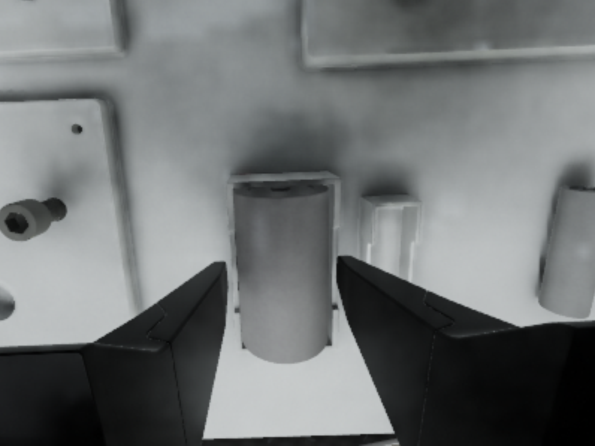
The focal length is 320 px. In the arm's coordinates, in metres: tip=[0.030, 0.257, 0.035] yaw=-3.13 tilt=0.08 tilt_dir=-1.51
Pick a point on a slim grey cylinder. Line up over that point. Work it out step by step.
Slim grey cylinder: at (591, 208)
Going straight down, the gripper lands at: (277, 249)
Error right in the picture ≈ 0.113 m
Error up in the picture ≈ 0.016 m
Picture right, in the arm's axes = (cos(yaw), sin(yaw)) = (cos(-3.13), sin(-3.13)) = (-1.000, -0.012)
Picture up, in the arm's axes = (-sin(yaw), cos(yaw)) = (0.012, -1.000)
Move = error right × picture right + error up × picture up = 0.113 × (-1.000, -0.012) + 0.016 × (0.012, -1.000) = (-0.113, -0.017) m
New position = tip + move = (0.030, 0.257) + (-0.113, -0.017) = (-0.083, 0.240) m
Length of the move = √((-0.113)² + (-0.017)²) = 0.114 m
Lined up already (within 0.02 m)? 0.114 ≥ 0.02, so no
